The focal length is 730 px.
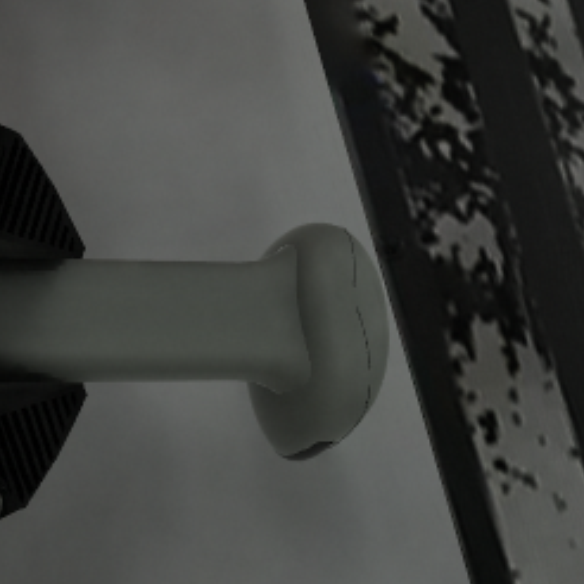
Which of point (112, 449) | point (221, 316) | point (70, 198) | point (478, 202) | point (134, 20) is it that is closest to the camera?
point (221, 316)

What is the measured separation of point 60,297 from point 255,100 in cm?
23.1

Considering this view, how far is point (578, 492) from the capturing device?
173.6 centimetres

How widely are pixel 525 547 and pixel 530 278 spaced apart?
70.2 cm

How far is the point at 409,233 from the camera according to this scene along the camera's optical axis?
1.66 m

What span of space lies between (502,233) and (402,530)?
163.3cm

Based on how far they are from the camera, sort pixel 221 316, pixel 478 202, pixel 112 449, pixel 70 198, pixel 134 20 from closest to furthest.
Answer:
pixel 221 316, pixel 112 449, pixel 70 198, pixel 134 20, pixel 478 202

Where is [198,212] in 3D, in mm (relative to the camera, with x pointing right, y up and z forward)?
(-43, 36, 344)

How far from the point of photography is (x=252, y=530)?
0.30 meters

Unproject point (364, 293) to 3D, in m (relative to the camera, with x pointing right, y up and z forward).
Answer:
(0.021, -0.001, 0.208)

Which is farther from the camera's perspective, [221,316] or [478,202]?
[478,202]

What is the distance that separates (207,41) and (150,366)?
239mm

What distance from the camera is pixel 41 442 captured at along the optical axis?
174 millimetres

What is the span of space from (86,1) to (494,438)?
146.0cm

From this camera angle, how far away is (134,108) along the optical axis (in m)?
0.34

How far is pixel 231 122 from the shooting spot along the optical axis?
0.37 m

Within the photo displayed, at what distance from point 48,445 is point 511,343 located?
66.89 inches

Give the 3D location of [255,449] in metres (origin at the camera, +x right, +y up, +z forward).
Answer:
(-0.016, -0.070, 0.319)

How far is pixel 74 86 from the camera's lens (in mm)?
327

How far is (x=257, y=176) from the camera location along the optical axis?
373 millimetres

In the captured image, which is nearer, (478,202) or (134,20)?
(134,20)

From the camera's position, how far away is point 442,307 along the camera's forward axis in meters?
1.65
